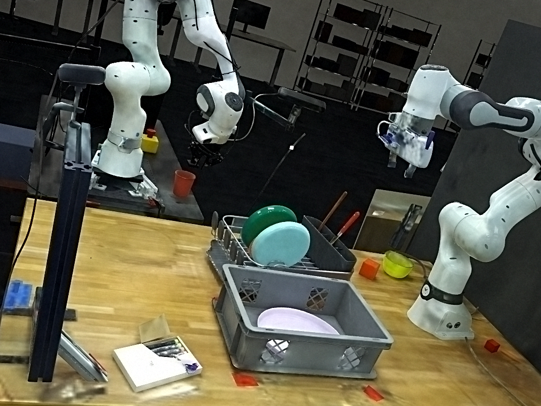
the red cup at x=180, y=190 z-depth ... 2.20 m
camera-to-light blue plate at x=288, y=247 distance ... 1.75 m
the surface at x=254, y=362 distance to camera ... 1.37 m
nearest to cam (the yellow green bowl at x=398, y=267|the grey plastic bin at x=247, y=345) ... the grey plastic bin
